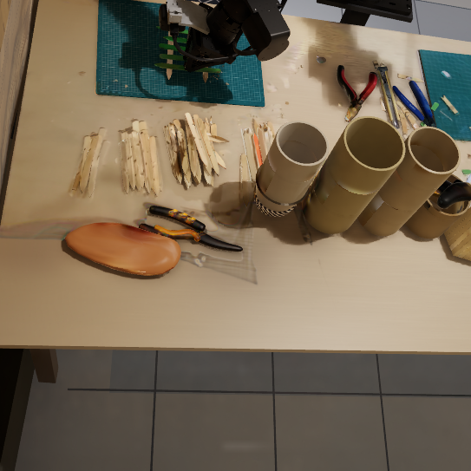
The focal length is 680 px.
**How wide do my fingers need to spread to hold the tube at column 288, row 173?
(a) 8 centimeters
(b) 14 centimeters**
(a)

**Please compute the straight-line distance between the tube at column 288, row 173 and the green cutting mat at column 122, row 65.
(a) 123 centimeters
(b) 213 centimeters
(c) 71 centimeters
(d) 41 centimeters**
(d)

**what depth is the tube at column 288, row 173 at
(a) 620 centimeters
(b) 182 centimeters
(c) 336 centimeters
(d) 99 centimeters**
(d)

